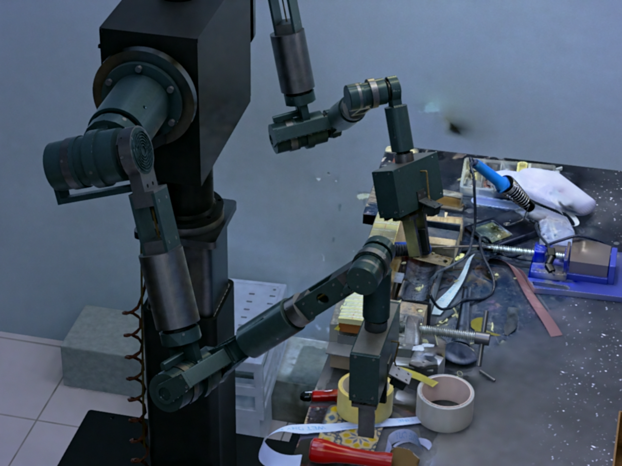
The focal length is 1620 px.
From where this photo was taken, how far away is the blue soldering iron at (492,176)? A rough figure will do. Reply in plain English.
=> About 300 cm from the camera.
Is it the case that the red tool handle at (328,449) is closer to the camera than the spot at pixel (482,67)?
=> yes
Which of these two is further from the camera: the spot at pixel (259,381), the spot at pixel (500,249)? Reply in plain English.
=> Looks like the spot at pixel (259,381).
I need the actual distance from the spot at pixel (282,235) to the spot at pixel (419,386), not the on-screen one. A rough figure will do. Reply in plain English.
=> Estimated: 128 cm.
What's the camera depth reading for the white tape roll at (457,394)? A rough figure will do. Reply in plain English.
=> Around 266 cm.
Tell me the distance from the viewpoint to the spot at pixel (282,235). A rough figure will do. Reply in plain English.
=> Roughly 386 cm from the viewpoint.
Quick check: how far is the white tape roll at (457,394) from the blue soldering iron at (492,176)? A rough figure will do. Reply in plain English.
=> Around 51 cm, point to point.
